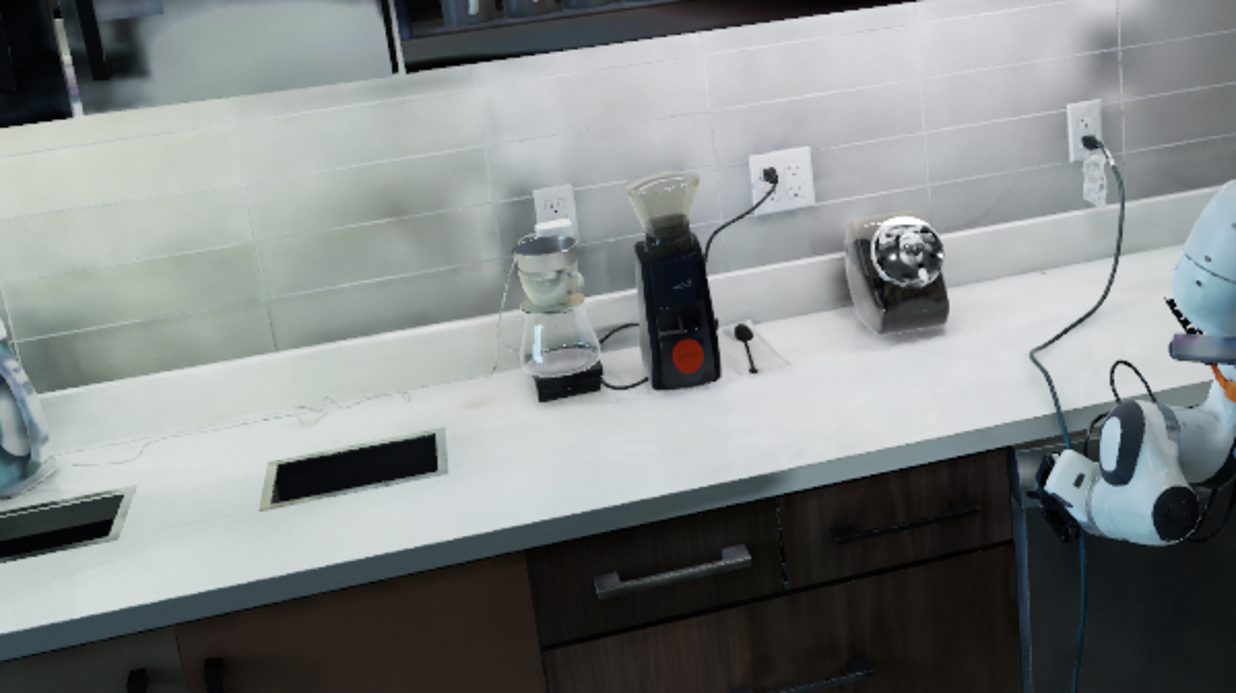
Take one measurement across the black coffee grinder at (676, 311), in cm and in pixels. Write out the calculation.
True size ≈ 33.9 cm
Edge pixels: (665, 190), (683, 389)
Apparent size = √((683 - 665)² + (389 - 190)²) = 200 px
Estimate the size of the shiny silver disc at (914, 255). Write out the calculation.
True size ≈ 12.8 cm
Edge pixels: (874, 235), (940, 268)
Apparent size = √((940 - 874)² + (268 - 235)²) = 74 px
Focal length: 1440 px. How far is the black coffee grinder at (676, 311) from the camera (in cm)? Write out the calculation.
Depth = focal length · true size / apparent size = 1440 · 33.9 / 200 = 244.1 cm
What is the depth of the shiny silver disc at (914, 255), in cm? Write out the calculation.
Depth = focal length · true size / apparent size = 1440 · 12.8 / 74 = 249.1 cm
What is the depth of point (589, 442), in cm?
225.4
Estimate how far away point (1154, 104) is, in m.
2.793
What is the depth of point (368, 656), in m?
2.020
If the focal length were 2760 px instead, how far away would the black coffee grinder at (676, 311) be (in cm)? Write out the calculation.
Depth = focal length · true size / apparent size = 2760 · 33.9 / 200 = 467.8 cm
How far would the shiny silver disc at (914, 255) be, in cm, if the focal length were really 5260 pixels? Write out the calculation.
Depth = focal length · true size / apparent size = 5260 · 12.8 / 74 = 909.8 cm
